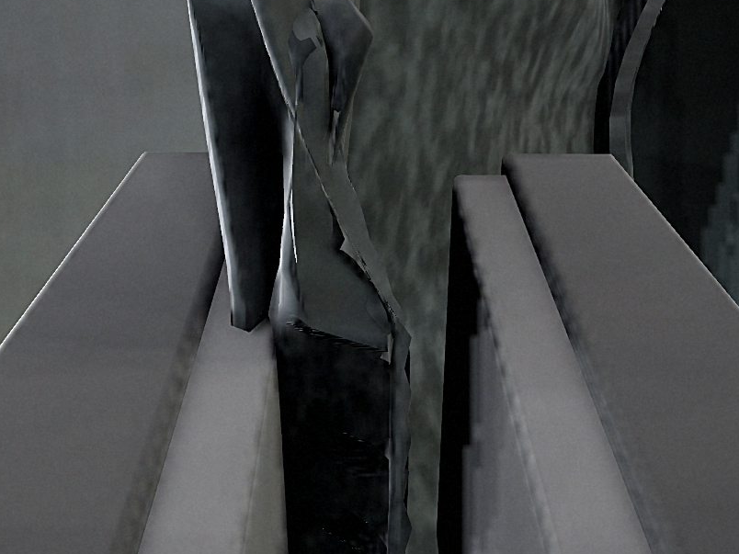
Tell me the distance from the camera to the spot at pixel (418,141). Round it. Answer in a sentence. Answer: From the viewpoint of this photo, the spot at pixel (418,141) is 12 cm away.
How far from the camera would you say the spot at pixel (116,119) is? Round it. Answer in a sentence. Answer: From where the picture was taken, the spot at pixel (116,119) is about 52 cm away.
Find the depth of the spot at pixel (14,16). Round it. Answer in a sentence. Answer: The estimated depth of the spot at pixel (14,16) from the camera is 49 cm.
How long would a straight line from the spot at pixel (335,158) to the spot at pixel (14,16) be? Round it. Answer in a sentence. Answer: Going straight from the spot at pixel (335,158) to the spot at pixel (14,16) covers 50 cm.
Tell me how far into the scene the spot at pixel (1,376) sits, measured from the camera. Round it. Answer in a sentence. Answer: The spot at pixel (1,376) lies at roughly 4 cm from the camera.
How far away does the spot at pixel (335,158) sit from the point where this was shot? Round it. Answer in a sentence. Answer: As far as I can tell, the spot at pixel (335,158) is 4 cm from the camera.
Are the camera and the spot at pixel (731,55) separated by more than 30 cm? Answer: Nope.
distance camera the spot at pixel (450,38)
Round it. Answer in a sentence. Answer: The range from the camera to the spot at pixel (450,38) is 11 cm.
